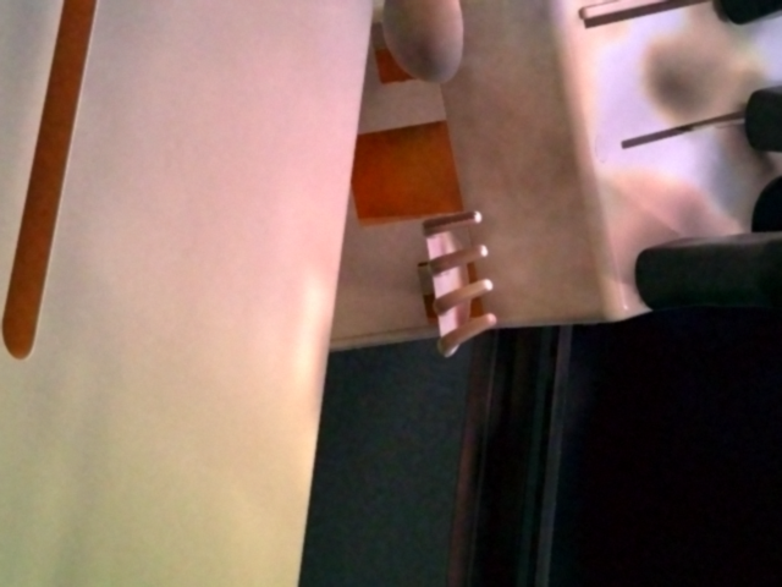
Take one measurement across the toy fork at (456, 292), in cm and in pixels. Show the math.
Actual size ≈ 2.4 cm
Opposite edges: (444, 216), (465, 339)
Size in the image = √((465 − 444)² + (339 − 216)²) = 125 px
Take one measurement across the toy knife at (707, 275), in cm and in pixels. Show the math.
Actual size ≈ 1.4 cm
Opposite edges: (707, 237), (708, 305)
Size in the image = √((708 − 707)² + (305 − 237)²) = 68 px
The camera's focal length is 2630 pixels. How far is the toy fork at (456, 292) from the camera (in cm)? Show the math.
Distance = focal length × actual size / size in the image = 2630 × 2.4 / 125 = 50.5 cm
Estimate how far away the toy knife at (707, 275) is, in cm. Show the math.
Distance = focal length × actual size / size in the image = 2630 × 1.4 / 68 = 54.1 cm
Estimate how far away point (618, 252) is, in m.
0.513
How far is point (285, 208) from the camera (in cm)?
38.7
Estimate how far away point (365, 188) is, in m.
0.569
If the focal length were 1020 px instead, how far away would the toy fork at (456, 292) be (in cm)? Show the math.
Distance = focal length × actual size / size in the image = 1020 × 2.4 / 125 = 19.6 cm
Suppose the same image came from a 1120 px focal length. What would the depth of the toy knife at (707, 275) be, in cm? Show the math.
Distance = focal length × actual size / size in the image = 1120 × 1.4 / 68 = 23.1 cm
